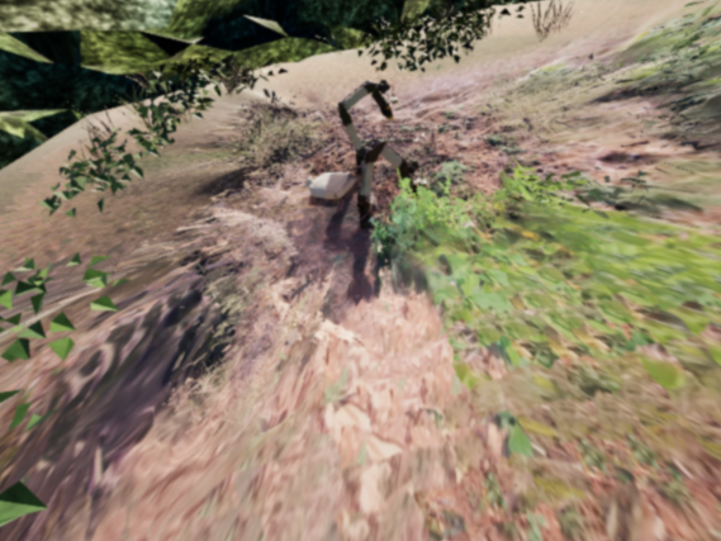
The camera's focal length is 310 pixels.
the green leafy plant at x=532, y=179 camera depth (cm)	141
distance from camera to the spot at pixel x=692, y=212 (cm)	136
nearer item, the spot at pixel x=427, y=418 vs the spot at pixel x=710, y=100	spot at pixel x=427, y=418
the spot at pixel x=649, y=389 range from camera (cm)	91
